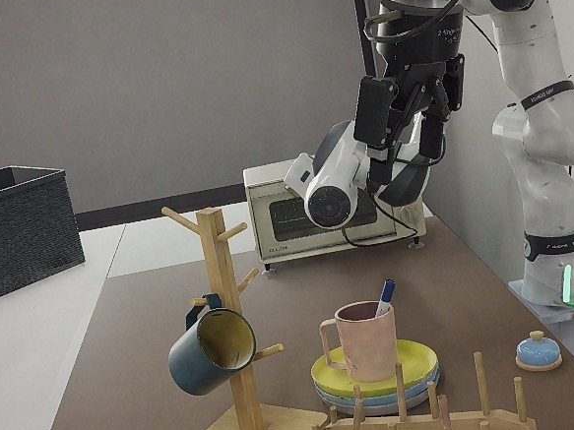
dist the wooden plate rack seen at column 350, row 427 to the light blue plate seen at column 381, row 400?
75 millimeters

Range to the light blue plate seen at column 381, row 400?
1146 millimeters

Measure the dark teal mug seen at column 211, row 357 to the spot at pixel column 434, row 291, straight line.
583 millimeters

